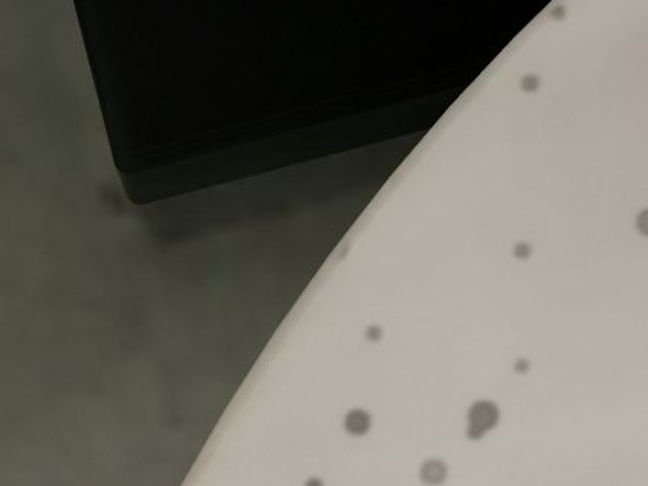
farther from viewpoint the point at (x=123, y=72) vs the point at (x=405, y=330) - the point at (x=123, y=72)
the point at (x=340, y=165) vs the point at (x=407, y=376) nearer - the point at (x=407, y=376)
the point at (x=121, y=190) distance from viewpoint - 1070 millimeters
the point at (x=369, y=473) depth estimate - 454 millimeters
